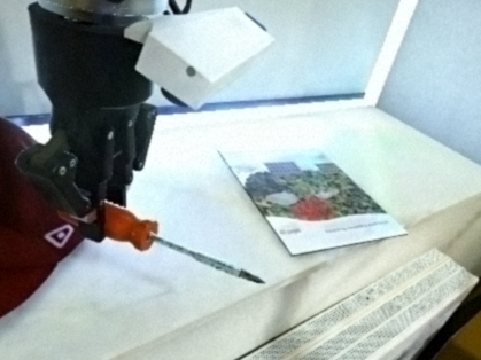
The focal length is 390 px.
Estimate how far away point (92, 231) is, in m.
0.32
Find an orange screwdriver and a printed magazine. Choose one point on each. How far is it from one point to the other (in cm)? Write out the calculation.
Orange screwdriver: at (125, 231), depth ≈ 32.5 cm
Printed magazine: at (293, 195), depth ≈ 63.0 cm
Difference across the image ≈ 17.7 cm
Depth difference = 63.0 - 32.5 = 30.5 cm
Straight-line distance = √(difference across the image² + depth difference²) = √(17.7² + 30.5²) = 35.3 cm
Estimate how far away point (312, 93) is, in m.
0.90
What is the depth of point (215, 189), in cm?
60.4
